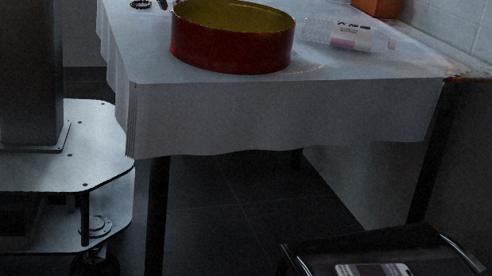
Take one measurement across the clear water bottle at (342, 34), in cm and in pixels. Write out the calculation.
Real size ≈ 21.2 cm
Endpoints: (302, 27), (389, 43)
Apparent size = √((389 - 302)² + (43 - 27)²) = 88 px
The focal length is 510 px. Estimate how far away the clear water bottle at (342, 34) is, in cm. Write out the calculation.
Depth = focal length · real size / apparent size = 510 · 21.2 / 88 = 122.9 cm
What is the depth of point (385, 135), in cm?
117.3
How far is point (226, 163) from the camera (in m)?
2.160
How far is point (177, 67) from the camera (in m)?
1.026
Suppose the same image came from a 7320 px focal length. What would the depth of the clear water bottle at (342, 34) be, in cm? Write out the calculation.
Depth = focal length · real size / apparent size = 7320 · 21.2 / 88 = 1763.5 cm
